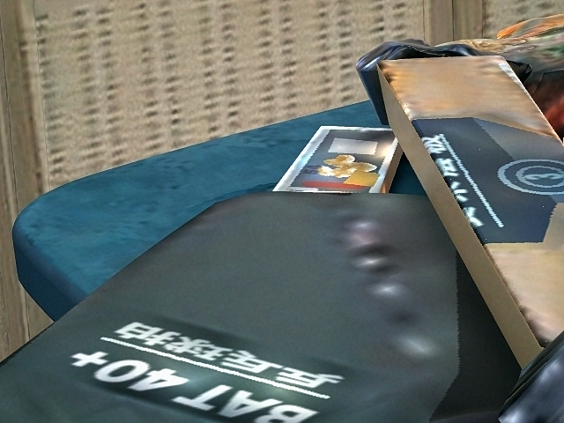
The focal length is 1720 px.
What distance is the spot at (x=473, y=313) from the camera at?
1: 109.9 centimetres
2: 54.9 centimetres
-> 2
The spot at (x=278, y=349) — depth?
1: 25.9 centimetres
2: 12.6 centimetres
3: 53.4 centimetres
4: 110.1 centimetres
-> 3
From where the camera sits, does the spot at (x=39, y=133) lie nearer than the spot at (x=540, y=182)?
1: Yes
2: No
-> 2
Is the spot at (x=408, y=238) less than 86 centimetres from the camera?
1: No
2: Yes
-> 2
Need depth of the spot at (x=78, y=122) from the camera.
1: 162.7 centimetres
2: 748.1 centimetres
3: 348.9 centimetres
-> 1
